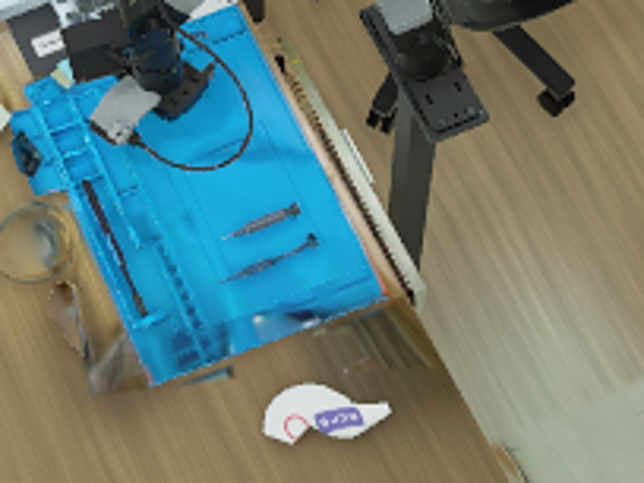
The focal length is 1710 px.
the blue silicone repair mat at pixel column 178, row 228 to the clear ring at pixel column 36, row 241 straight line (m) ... 0.17
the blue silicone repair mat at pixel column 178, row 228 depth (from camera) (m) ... 2.09
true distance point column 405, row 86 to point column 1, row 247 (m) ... 0.54
